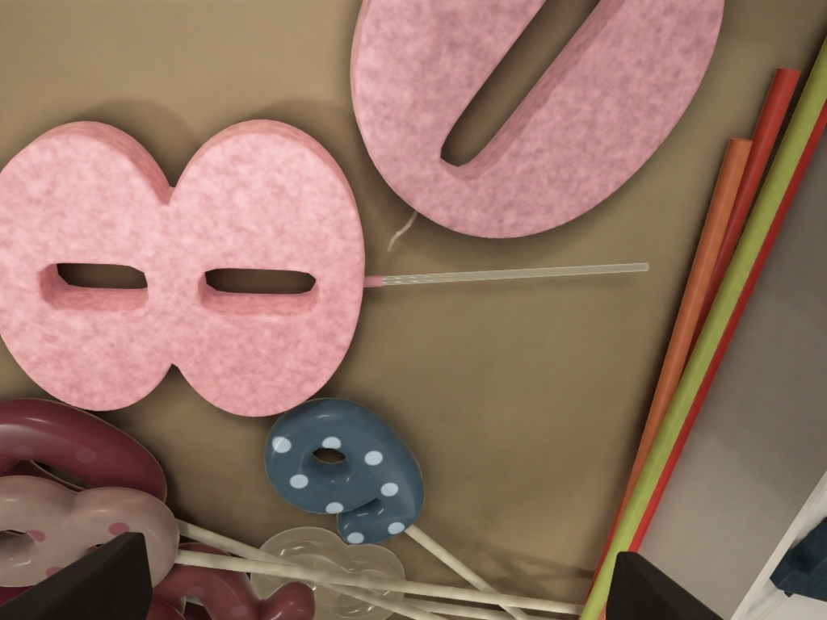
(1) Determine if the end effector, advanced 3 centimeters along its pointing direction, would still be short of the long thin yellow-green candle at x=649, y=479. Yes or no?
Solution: yes
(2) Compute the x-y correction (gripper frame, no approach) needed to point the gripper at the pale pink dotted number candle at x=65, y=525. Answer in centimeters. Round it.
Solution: To line the gripper up with the pale pink dotted number candle at x=65, y=525 in its own frame, it should move 7 centimeters to the left and 2 centimeters down.
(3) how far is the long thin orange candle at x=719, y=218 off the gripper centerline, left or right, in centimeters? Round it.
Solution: 8 centimeters to the right or so.
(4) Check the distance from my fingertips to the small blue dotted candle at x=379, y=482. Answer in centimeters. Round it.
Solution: approx 6 centimeters
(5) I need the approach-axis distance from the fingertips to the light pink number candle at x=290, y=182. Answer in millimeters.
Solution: Close to 42 millimeters.
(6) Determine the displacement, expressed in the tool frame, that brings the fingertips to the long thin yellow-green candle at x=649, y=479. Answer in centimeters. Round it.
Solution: Move the gripper 7 centimeters to the right, 3 centimeters down and 7 centimeters forward.
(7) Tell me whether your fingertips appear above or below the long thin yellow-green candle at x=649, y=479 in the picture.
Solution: In the picture, the fingertips are below the long thin yellow-green candle at x=649, y=479.
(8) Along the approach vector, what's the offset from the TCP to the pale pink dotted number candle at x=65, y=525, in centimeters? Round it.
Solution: Looks like 3 centimeters.
